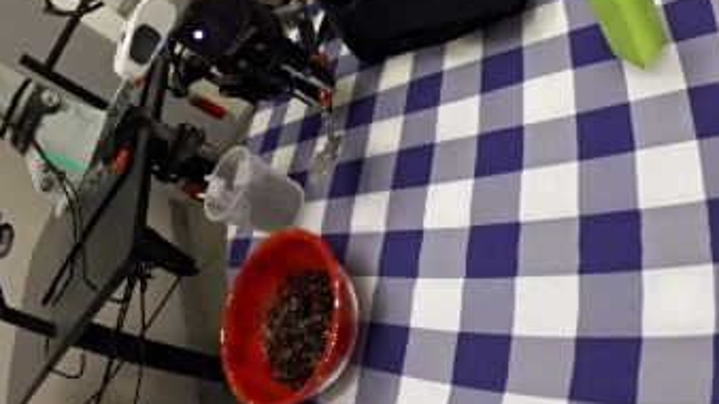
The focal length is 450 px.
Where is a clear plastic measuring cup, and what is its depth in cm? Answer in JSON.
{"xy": [256, 183], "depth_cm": 43.3}
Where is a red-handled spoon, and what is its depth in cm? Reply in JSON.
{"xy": [324, 158], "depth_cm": 42.2}
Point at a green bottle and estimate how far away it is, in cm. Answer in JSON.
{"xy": [628, 5], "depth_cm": 24.3}
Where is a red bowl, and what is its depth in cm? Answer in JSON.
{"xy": [249, 392], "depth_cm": 34.2}
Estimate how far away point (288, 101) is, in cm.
63.0
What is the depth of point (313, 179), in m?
0.390
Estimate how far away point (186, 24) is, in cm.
34.5
